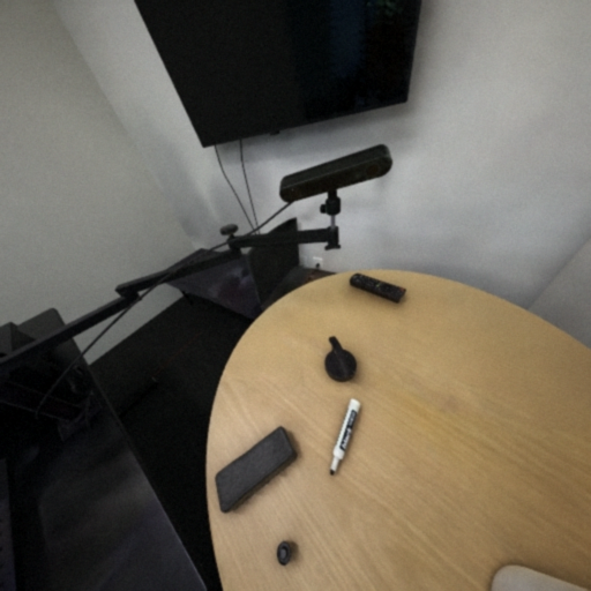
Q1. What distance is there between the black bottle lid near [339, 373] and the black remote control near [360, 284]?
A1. They're about 287 millimetres apart.

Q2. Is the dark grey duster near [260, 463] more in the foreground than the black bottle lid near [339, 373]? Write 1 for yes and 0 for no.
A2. 1

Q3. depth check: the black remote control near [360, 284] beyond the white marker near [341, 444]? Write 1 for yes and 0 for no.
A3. 1

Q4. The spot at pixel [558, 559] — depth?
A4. The camera is 215 millimetres from the spot at pixel [558, 559].

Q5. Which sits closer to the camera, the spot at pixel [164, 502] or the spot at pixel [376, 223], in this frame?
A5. The spot at pixel [164, 502], it seems.

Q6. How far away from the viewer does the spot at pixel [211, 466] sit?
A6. That's 331 millimetres.

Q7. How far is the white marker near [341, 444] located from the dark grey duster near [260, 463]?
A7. They're about 134 millimetres apart.

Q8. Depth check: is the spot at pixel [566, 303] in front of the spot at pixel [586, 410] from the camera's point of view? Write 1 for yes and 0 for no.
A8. 0

